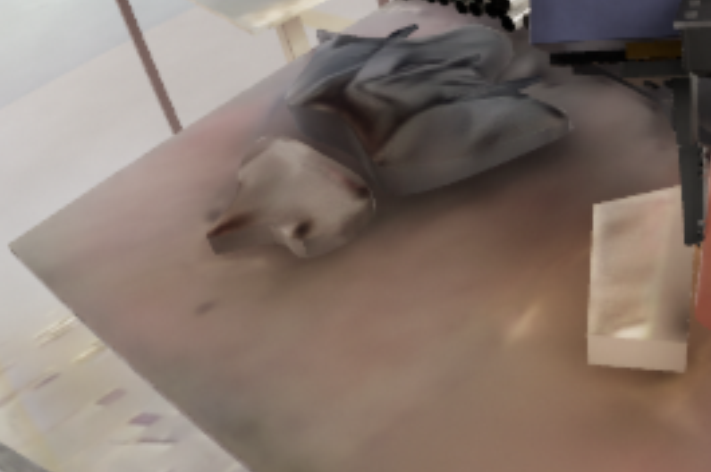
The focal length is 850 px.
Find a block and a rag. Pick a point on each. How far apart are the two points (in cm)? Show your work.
Block: pixel (661, 258), depth ≈ 32.5 cm
Rag: pixel (277, 197), depth ≈ 45.0 cm
Gap across the image ≈ 17.5 cm
Depth gap = 45.0 − 32.5 = 12.5 cm
Distance = √(gap across the image² + depth gap²) = √(17.5² + 12.5²) = 21.5 cm
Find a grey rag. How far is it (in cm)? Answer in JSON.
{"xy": [417, 122], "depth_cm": 45.3}
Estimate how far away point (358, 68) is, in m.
0.517
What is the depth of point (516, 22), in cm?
58.5
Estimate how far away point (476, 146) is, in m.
0.445
